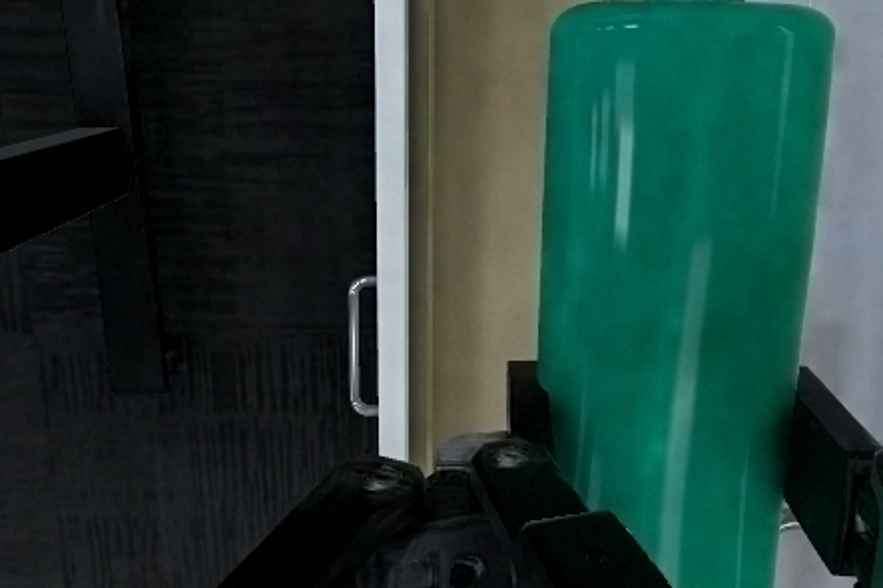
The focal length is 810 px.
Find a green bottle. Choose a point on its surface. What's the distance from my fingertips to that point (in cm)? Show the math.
Where the fingertips would meet: pixel (649, 403), depth ≈ 16.5 cm
Green bottle: pixel (712, 116), depth ≈ 12.3 cm
Ahead = object depth − fingertip depth = 12.3 − 16.5 = -4.2 cm
Right of the fingertips ≈ 0.0 cm
Down from the fingertips ≈ -5.3 cm
Total distance = √(ahead² + right² + down²) = √((-4.2)² + 0.0² + (-5.3)²) = 6.8 cm
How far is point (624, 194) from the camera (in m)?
0.127
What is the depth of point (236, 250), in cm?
105.2
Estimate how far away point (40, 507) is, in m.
1.129
